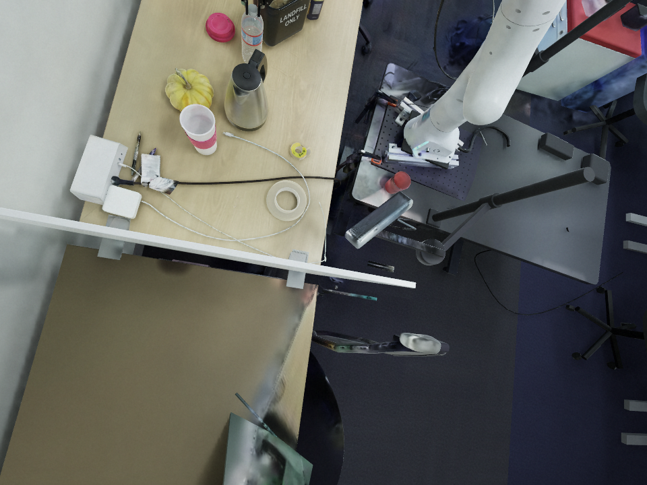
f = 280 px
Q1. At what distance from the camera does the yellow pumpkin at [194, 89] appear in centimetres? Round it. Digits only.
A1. 87

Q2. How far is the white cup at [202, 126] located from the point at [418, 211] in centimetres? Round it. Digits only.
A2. 83

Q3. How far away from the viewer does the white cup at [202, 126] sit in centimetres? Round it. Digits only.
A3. 86

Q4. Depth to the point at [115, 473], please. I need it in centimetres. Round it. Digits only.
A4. 77

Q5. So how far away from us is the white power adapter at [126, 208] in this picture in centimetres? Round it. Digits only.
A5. 81

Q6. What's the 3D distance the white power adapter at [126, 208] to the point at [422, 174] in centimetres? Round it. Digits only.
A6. 104

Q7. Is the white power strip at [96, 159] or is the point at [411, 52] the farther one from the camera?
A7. point at [411, 52]

